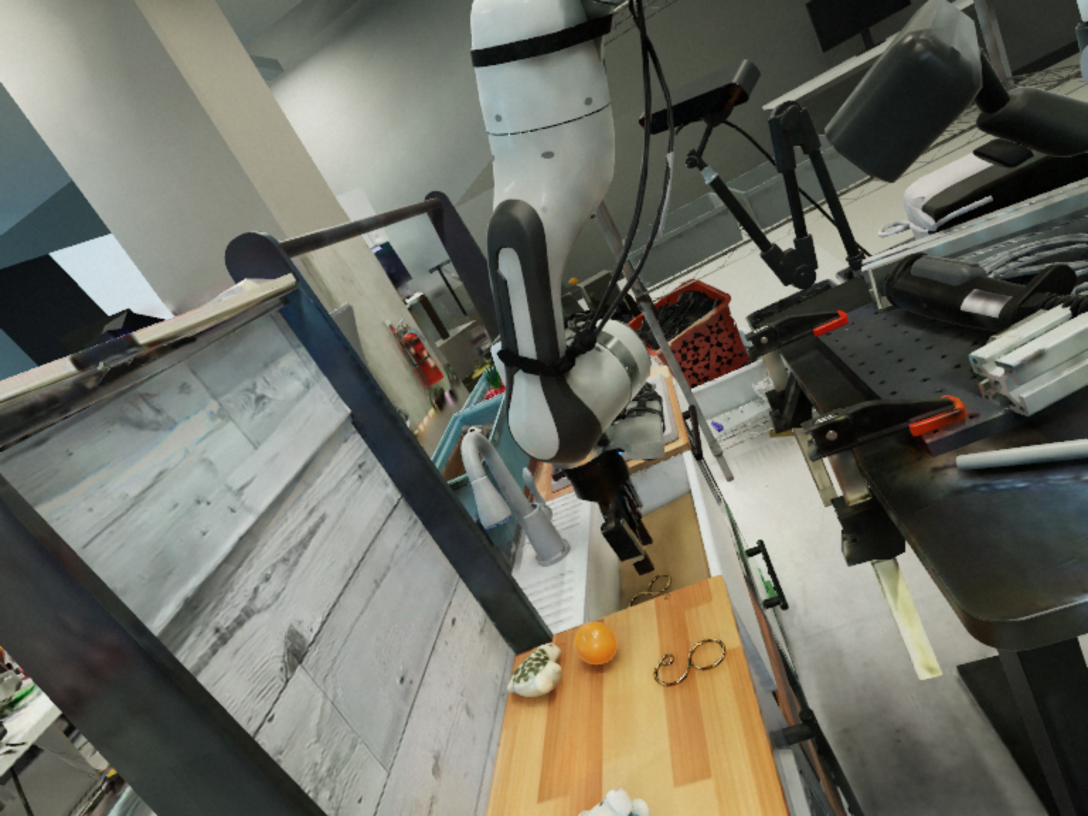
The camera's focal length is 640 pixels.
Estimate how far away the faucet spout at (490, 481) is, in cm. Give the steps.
Real span ≈ 11.8 cm
Endpoints: (466, 433), (509, 519)
Apparent span = sqrt((509 - 466)^2 + (519 - 433)^2) = 96 px
Distance = focal length * real span / apparent span = 640 * 11.8 / 96 = 78.7 cm
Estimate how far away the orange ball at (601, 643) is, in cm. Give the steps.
Real span ≈ 4.2 cm
Endpoints: (574, 643), (617, 643)
Apparent span = 617 - 574 = 43 px
Distance = focal length * real span / apparent span = 640 * 4.2 / 43 = 62.5 cm
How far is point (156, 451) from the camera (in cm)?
40.2
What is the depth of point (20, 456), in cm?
32.6
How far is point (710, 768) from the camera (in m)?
0.48
